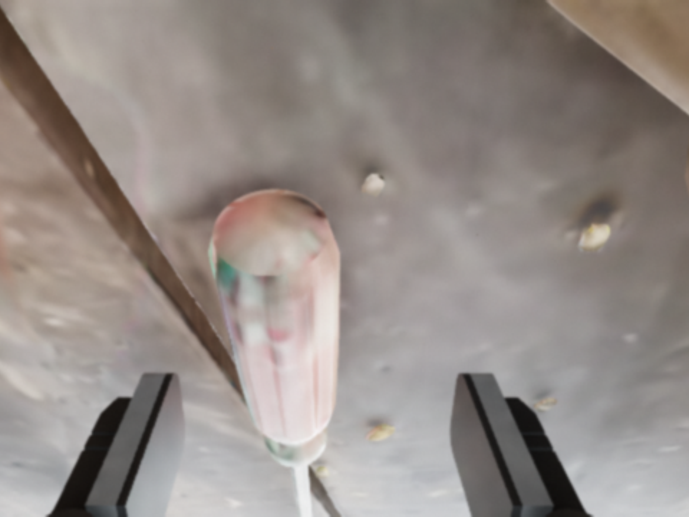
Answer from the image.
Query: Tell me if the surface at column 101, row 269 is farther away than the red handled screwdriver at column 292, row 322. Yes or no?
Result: Yes.
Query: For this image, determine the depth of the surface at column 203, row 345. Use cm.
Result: Around 15.6 cm.
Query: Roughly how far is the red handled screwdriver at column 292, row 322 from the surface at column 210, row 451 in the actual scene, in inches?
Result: Around 5.3 in.
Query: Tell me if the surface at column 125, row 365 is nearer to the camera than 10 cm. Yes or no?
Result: No.
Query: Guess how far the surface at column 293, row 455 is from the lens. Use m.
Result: Around 0.156 m.
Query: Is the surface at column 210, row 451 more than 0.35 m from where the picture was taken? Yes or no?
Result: No.
